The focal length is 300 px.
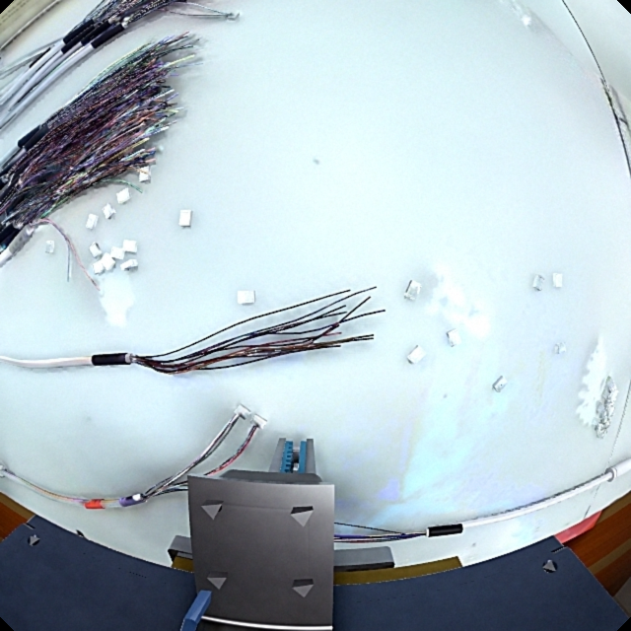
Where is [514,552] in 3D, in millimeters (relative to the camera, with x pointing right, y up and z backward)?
(53, -63, -49)

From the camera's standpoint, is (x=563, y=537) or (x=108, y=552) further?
(x=563, y=537)

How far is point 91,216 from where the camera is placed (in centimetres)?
14.8

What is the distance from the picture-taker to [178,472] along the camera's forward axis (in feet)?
0.54

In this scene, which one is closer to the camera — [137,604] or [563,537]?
[137,604]

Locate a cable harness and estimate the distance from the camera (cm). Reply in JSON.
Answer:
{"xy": [39, 363], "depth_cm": 15.1}

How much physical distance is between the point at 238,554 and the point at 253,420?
0.12 meters

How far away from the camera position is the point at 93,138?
0.451 ft

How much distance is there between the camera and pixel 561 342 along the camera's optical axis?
0.16 metres

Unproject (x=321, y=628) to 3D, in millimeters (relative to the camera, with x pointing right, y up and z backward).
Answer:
(1, -62, -36)

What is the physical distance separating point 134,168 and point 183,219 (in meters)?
0.05

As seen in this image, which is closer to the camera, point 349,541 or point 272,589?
point 272,589

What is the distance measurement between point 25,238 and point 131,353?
0.459 feet

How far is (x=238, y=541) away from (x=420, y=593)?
4.4 cm

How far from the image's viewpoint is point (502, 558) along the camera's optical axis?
0.05 m

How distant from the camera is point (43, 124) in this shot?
13.6 centimetres

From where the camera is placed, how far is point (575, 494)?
16.2 cm

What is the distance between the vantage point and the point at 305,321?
143 mm
